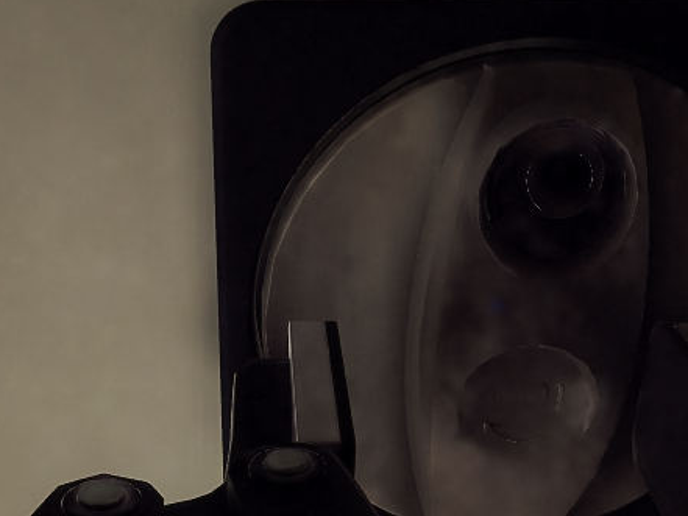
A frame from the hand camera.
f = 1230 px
Tell me which way, left or right, the TCP should go for the surface at (53, 460). Answer: Left.
Euclidean distance, fingertips → the surface at (652, 103)? Answer: Roughly 4.2 cm.
How far above or below the gripper's pointing line is the surface at (53, 460) in the wrist camera image? Answer: Down: 2.2 cm.
